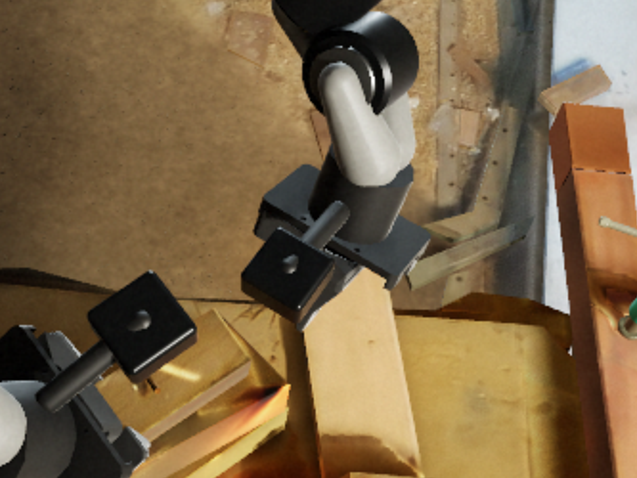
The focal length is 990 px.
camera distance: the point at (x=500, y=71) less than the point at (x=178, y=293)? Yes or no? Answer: No.
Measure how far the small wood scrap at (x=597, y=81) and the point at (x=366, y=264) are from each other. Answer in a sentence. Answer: The real-world distance between the small wood scrap at (x=597, y=81) and the point at (x=366, y=264) is approximately 1.32m.
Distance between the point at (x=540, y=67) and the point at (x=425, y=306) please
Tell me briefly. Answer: Straight-line distance, the point at (x=540, y=67) to the point at (x=425, y=306): 0.63m.
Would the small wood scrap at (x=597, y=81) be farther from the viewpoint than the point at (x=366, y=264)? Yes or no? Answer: Yes.
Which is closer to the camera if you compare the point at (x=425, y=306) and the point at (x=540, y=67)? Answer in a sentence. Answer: Of the point at (x=425, y=306) and the point at (x=540, y=67), the lower depth value goes to the point at (x=425, y=306).
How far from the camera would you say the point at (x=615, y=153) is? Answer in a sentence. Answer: Relative to the camera, the point at (x=615, y=153) sits at a depth of 0.86m.
